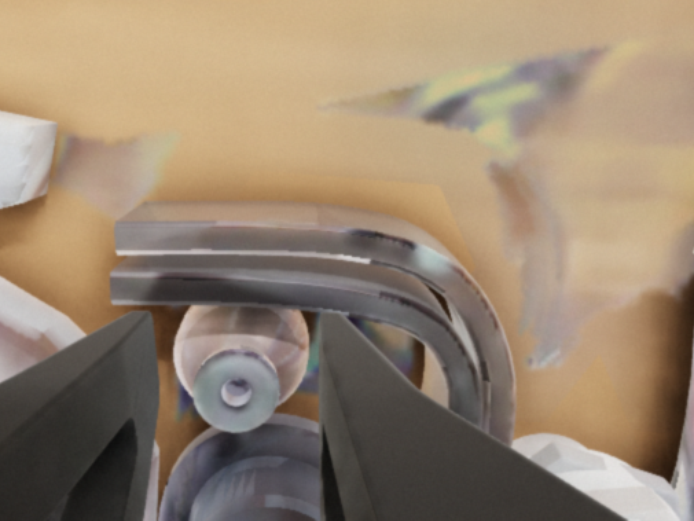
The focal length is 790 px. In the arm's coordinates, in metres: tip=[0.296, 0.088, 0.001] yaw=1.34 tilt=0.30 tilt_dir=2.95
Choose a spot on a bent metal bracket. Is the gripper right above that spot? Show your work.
Bent metal bracket: pixel (228, 230)
Where the gripper would land: (247, 318)
Gap right in the picture ≈ -0.001 m
Gap up in the picture ≈ 0.015 m
Picture right, in the arm's axes = (cos(yaw), sin(yaw)) = (cos(1.34), sin(1.34)) = (0.229, 0.973)
Picture up, in the arm's axes = (-sin(yaw), cos(yaw)) = (-0.973, 0.229)
Move = gap right · picture right + gap up · picture up = -0.001 · (0.229, 0.973) + 0.015 · (-0.973, 0.229) = (-0.015, 0.002) m
Target = tip + move = (0.296, 0.088) + (-0.015, 0.002) = (0.281, 0.090) m
Length of the move = √((-0.015)² + 0.002²) = 0.015 m
Lined up (within 0.02 m)? 0.015 < 0.02, so yes
